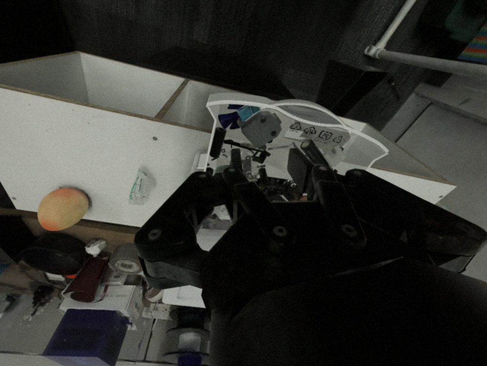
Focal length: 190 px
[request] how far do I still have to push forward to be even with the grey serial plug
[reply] Around 3.1 cm.
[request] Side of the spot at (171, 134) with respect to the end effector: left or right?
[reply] Left.
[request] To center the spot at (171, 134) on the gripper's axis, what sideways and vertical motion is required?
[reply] 12.7 cm left / 3.2 cm down.
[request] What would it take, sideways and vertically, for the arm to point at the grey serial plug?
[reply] 0.1 cm left / 1.5 cm up.
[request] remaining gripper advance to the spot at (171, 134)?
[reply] Around 16.4 cm.
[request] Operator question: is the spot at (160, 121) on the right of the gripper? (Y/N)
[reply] N.
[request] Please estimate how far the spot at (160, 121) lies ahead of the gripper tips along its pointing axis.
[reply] Around 16.5 cm.
